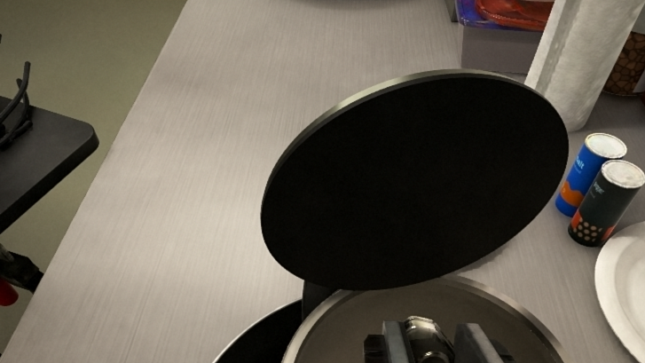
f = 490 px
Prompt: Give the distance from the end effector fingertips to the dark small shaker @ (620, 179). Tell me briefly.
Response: The separation between the fingertips and the dark small shaker @ (620, 179) measures 15.4 in.

